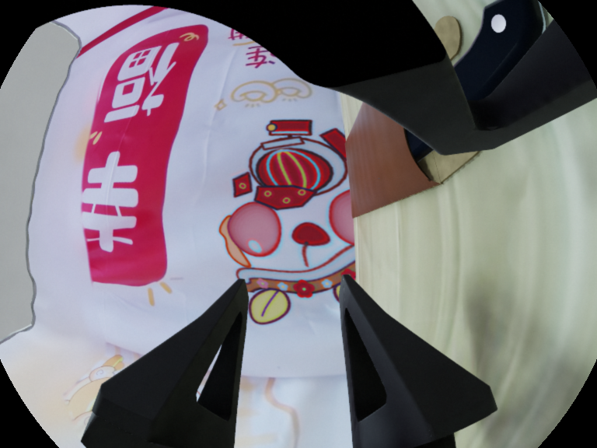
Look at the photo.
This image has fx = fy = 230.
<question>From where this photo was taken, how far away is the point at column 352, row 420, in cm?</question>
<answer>Around 6.5 cm.</answer>
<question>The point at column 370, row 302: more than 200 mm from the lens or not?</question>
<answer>Nope</answer>
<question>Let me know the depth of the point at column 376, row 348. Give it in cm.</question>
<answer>Somewhere near 5.2 cm.</answer>
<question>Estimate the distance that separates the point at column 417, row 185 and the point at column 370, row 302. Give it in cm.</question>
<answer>About 9.0 cm, straight-line.</answer>
